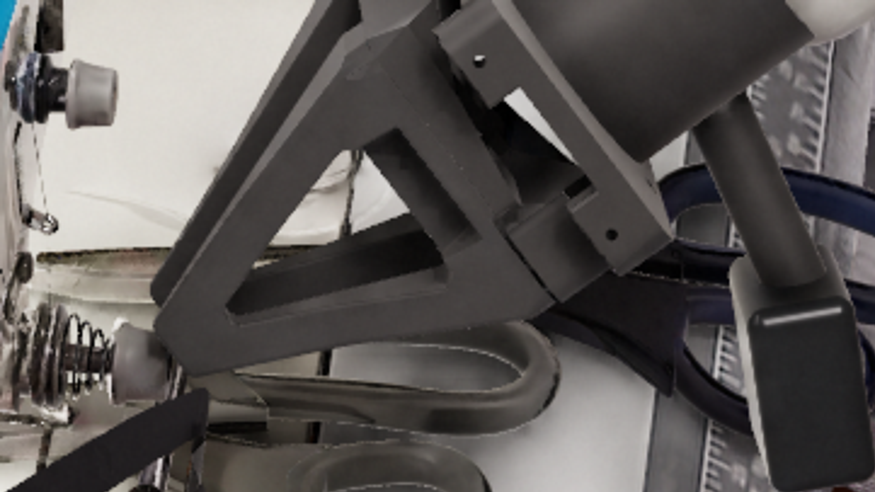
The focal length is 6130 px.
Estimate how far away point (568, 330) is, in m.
1.435
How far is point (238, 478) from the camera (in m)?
1.400
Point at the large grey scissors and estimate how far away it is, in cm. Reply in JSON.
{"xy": [260, 483], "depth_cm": 139.9}
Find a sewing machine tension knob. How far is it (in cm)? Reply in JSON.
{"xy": [144, 367], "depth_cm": 127.2}
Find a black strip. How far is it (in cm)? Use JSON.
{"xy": [66, 485], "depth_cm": 123.6}
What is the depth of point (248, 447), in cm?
140.4
